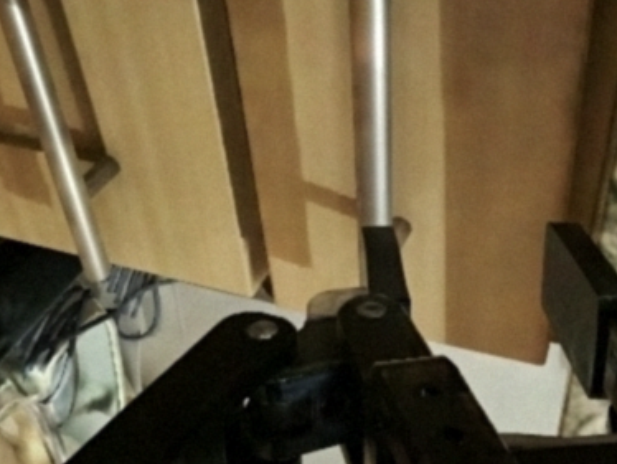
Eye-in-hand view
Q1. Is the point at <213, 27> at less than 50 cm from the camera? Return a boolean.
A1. True

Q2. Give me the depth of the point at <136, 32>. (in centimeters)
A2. 26.0 cm.

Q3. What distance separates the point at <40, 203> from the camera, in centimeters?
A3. 34.3 cm.

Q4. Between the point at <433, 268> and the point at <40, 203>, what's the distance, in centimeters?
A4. 18.4 cm.

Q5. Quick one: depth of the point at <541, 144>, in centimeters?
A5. 22.3 cm.

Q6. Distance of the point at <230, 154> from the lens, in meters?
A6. 0.283 m.

